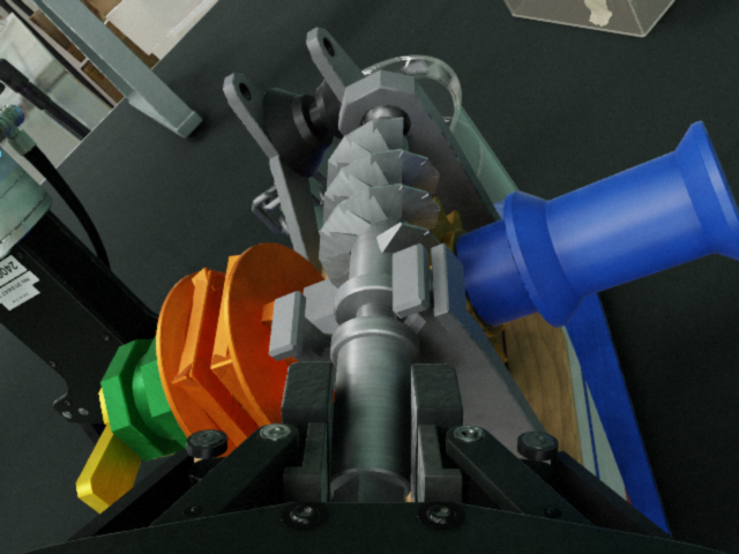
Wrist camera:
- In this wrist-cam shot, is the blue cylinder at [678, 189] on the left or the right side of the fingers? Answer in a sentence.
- In the photo, the blue cylinder at [678, 189] is found to the right of the gripper.
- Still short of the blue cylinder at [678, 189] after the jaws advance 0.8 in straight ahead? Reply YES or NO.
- YES
